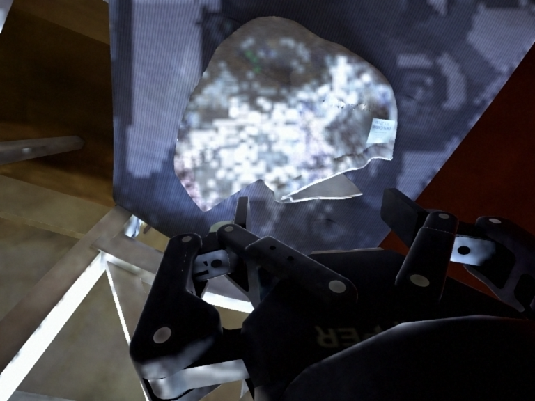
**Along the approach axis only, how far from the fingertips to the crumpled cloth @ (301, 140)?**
3.7 centimetres

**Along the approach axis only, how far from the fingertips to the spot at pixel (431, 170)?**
12.4 centimetres

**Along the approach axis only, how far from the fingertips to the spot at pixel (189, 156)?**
4.2 centimetres

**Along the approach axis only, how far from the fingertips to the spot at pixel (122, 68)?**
14.0 centimetres

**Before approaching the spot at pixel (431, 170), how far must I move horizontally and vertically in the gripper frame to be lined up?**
Right by 17.3 centimetres and down by 2.1 centimetres

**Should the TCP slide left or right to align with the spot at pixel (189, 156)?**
Left

